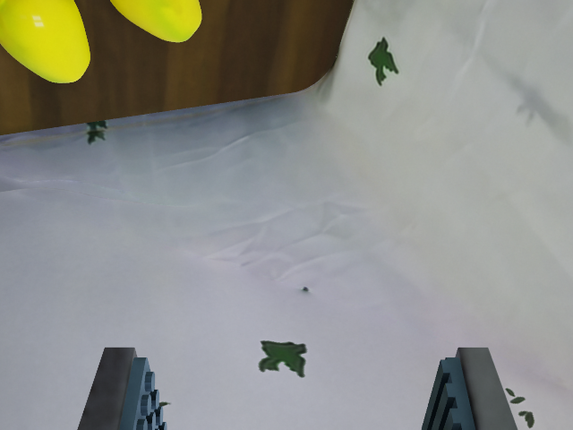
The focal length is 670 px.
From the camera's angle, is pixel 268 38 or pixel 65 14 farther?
pixel 268 38

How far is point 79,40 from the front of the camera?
1.792 feet

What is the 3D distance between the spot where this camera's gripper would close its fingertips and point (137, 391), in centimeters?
2.7

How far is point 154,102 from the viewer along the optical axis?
27.64 inches

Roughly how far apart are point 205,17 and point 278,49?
0.105 metres

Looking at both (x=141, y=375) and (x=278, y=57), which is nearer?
(x=141, y=375)

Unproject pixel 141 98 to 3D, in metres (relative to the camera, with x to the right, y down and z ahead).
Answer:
(-0.150, -0.121, 0.689)

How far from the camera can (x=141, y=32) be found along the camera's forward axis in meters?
0.630

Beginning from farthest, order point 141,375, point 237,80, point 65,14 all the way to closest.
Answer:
point 237,80 > point 65,14 > point 141,375

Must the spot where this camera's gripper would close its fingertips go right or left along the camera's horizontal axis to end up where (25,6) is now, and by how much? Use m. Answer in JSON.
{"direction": "left", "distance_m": 0.196}

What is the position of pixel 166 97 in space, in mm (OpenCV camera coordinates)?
(-127, -124, 704)

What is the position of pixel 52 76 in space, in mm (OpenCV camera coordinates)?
(-198, -117, 563)

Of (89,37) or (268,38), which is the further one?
(268,38)

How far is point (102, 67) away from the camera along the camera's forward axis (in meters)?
0.639

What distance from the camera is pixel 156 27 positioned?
0.561 m

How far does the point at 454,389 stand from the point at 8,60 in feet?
1.906

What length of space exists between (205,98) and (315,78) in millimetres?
140

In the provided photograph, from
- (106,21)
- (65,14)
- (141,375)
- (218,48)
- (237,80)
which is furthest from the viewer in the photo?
(237,80)

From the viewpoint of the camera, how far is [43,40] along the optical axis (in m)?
0.514

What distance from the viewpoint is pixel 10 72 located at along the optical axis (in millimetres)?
598

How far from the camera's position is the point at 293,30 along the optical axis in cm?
71.5

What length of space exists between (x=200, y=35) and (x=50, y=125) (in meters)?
0.175

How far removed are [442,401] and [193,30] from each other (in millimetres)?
536

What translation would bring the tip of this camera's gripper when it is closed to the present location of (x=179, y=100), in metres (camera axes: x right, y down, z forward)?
(-0.117, -0.153, 0.603)

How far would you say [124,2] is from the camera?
53.3 centimetres

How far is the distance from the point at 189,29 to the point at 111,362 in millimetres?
519
